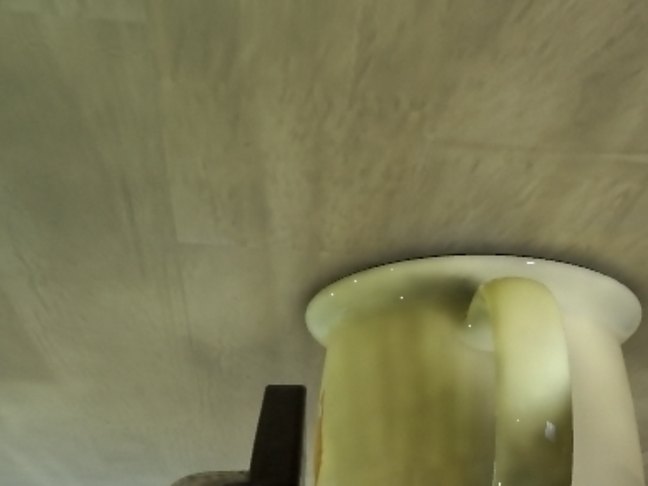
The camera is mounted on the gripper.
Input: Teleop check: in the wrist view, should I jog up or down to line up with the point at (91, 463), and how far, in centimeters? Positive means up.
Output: -16.0
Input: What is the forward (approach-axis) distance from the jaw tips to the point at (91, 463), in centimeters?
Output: 29.1
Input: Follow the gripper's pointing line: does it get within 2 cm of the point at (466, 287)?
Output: yep
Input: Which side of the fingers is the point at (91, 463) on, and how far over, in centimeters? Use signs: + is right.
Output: -15.6
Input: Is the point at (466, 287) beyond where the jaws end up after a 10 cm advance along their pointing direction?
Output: nope
